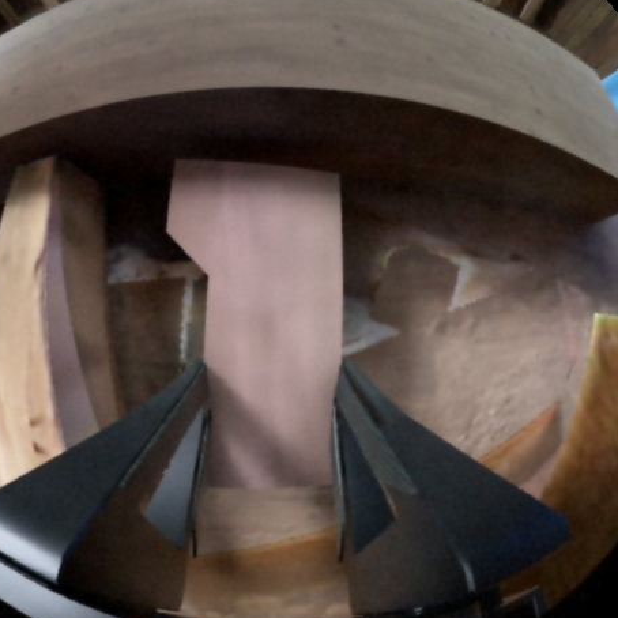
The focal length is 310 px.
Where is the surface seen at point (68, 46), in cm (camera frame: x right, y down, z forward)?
(-10.2, -11.5, 6.6)

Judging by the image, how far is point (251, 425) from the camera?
0.294ft

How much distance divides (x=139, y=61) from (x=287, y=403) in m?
0.129

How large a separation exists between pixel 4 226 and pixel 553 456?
32.8 cm

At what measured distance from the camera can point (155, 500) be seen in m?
0.068

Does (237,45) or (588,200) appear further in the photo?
(588,200)

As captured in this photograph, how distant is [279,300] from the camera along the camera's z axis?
0.094 metres

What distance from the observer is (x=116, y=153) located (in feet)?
0.318

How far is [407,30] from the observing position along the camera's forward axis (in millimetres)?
83

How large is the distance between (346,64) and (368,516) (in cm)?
13.8

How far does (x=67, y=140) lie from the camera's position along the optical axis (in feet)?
0.261

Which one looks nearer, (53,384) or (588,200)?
(53,384)

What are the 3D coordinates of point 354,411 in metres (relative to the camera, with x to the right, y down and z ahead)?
(0.012, 0.025, 0.072)

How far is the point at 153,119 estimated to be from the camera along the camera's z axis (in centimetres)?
8.1

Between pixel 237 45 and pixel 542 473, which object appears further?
pixel 542 473

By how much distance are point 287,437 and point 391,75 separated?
4.85 inches

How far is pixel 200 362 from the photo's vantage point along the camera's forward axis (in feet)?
0.292
